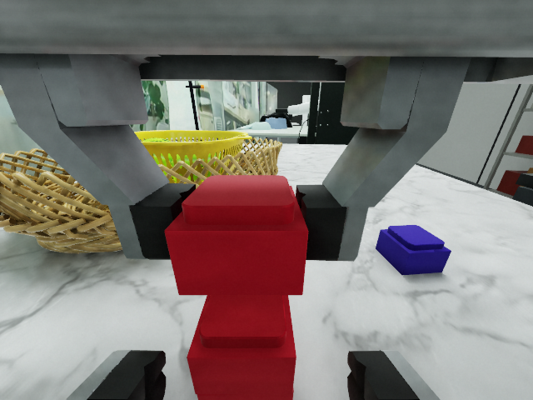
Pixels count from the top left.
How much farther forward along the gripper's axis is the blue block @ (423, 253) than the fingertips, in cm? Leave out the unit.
7.0

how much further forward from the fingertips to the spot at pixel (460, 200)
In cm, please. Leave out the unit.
21.0

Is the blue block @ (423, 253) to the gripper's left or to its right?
right

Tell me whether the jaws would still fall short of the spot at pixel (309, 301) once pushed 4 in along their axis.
No.

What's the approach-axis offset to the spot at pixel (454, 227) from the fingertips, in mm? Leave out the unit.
139

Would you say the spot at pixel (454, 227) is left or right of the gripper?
right

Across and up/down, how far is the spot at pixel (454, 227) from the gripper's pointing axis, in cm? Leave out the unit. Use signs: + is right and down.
(19.7, -2.3)

